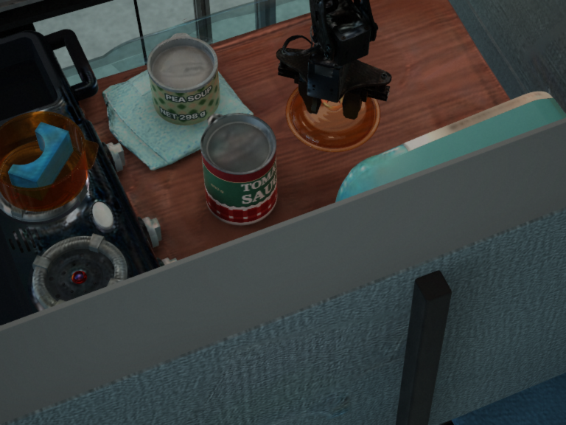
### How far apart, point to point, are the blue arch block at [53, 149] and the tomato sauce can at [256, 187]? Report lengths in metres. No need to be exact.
0.2 meters.

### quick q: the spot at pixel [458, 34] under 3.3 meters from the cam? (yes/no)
Yes.

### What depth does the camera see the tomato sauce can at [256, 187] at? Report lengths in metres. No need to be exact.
1.2 meters.

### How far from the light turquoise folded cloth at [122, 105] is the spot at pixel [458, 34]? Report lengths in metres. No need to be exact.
0.4 meters.

